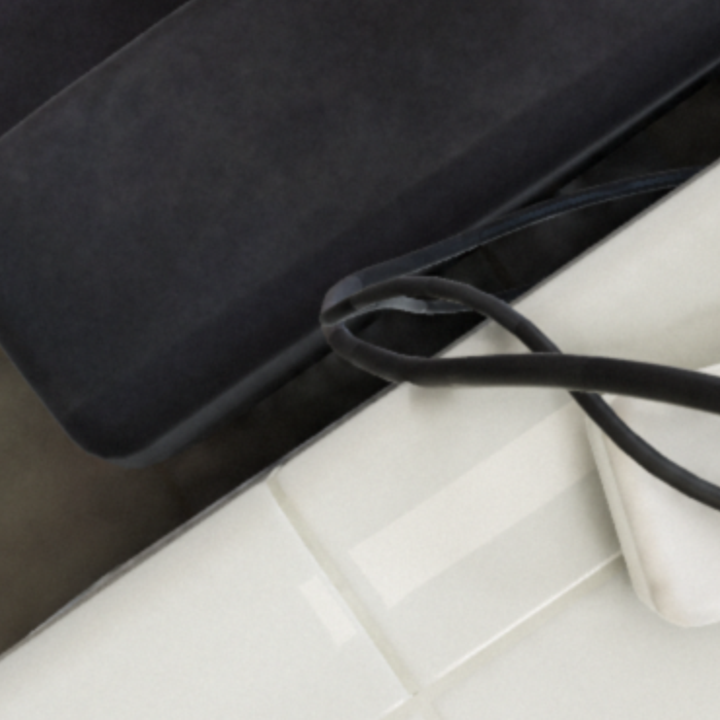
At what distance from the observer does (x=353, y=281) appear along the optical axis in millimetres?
482

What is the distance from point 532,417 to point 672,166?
38.71 inches

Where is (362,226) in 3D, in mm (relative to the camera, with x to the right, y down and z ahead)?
(1, -57, 661)

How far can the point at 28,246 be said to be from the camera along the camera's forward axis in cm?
65.7

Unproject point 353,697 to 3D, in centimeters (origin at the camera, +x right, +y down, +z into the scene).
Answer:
(-0.2, 7.0, 32.0)

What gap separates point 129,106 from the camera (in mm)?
658

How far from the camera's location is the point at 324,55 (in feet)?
2.166

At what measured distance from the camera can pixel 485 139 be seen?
66.1cm

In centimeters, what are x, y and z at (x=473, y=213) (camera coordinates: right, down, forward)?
(4.9, -6.4, 67.2)

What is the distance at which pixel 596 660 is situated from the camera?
12.65 inches

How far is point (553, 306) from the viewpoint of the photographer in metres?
0.318

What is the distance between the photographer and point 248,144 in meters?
0.660

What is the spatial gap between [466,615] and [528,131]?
0.376m

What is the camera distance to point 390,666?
0.321 meters
